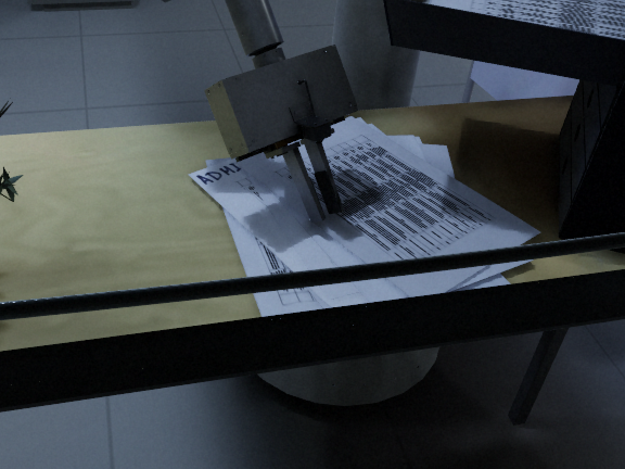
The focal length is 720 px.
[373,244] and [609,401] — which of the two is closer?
[373,244]

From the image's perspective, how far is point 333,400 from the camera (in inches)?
60.31

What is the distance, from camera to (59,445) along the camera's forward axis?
57.56 inches

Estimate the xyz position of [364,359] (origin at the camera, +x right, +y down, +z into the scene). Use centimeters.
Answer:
(10.3, 25.2, 145.4)

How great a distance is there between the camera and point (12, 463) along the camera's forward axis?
4.662ft

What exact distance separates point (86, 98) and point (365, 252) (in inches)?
78.47

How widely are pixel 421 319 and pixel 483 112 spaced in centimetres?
65.4

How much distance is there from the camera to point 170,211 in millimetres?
876

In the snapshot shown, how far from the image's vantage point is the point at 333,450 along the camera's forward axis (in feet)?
4.992

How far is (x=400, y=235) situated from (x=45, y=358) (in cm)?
47.6

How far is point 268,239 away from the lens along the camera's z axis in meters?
0.840

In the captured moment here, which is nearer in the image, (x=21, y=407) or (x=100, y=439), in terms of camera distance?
(x=21, y=407)

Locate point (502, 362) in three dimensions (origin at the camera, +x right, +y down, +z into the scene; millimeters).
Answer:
(458, 307, 1760)

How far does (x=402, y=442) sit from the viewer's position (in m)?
1.554

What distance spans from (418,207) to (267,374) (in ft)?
2.513

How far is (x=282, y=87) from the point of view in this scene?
0.805 metres

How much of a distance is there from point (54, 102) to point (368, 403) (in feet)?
5.353

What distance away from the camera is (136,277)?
2.561 ft

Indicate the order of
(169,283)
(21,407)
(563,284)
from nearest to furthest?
1. (563,284)
2. (21,407)
3. (169,283)

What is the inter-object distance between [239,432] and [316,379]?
0.208m

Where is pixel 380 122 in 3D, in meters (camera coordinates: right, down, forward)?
(0.101, -0.168, 1.085)

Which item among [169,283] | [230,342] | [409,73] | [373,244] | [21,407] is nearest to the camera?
[230,342]

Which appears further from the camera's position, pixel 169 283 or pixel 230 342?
pixel 169 283
